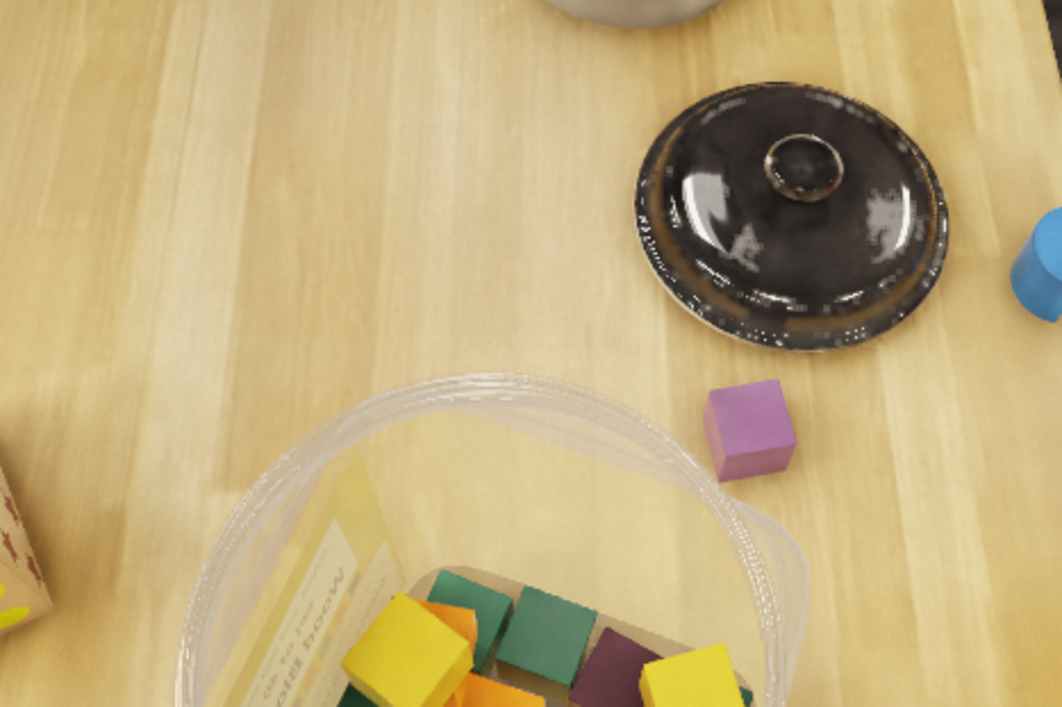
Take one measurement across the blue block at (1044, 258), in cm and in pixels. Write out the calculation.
Actual span ≈ 4.1 cm
Opposite edges: (1044, 214), (1044, 319)
Span in pixels = 319 - 214 = 105 px
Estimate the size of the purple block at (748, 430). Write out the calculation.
Actual span ≈ 3.3 cm
Opposite edges: (740, 384), (757, 474)
Span in pixels = √((757 - 740)² + (474 - 384)²) = 92 px
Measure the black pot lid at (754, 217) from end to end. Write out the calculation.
Actual span ≈ 12.3 cm
Opposite edges: (634, 217), (947, 217)
Span in pixels = 947 - 634 = 313 px
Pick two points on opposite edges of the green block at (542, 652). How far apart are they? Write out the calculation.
Actual span ≈ 3.2 cm
Opposite edges: (529, 688), (563, 598)
Span in pixels = √((563 - 529)² + (688 - 598)²) = 96 px
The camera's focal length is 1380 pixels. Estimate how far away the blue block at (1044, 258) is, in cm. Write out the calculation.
Depth = focal length × actual span / span in pixels = 1380 × 4.1 / 105 = 53.9 cm
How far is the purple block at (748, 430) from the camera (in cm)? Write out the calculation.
Depth = focal length × actual span / span in pixels = 1380 × 3.3 / 92 = 49.5 cm
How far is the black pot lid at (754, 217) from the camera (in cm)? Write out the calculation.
Depth = focal length × actual span / span in pixels = 1380 × 12.3 / 313 = 54.2 cm
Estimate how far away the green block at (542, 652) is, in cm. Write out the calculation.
Depth = focal length × actual span / span in pixels = 1380 × 3.2 / 96 = 46.0 cm
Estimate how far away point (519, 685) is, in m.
0.447
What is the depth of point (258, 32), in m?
0.582
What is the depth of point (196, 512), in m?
0.475
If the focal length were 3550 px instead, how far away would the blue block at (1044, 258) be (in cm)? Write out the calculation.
Depth = focal length × actual span / span in pixels = 3550 × 4.1 / 105 = 138.6 cm
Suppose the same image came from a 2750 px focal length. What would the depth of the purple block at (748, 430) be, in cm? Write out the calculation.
Depth = focal length × actual span / span in pixels = 2750 × 3.3 / 92 = 98.6 cm
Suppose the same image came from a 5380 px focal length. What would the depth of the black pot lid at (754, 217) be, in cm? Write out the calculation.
Depth = focal length × actual span / span in pixels = 5380 × 12.3 / 313 = 211.4 cm
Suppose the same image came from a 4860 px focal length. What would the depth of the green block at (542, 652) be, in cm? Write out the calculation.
Depth = focal length × actual span / span in pixels = 4860 × 3.2 / 96 = 162.0 cm
